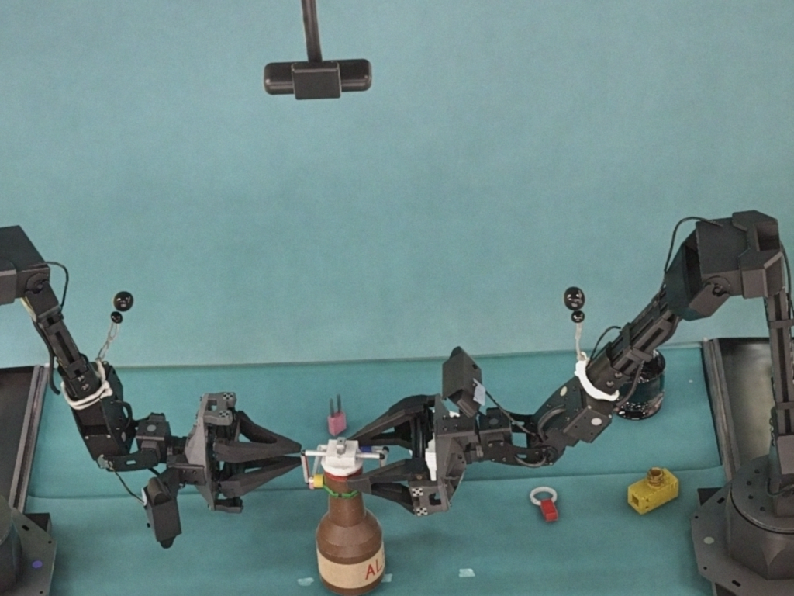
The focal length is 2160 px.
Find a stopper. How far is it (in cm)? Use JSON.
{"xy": [349, 461], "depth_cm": 236.5}
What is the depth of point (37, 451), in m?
2.682
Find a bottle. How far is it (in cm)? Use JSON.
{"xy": [346, 556], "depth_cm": 242.6}
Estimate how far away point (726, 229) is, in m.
2.213
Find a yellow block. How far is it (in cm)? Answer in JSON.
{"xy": [663, 483], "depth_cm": 254.7}
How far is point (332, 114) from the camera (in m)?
2.575
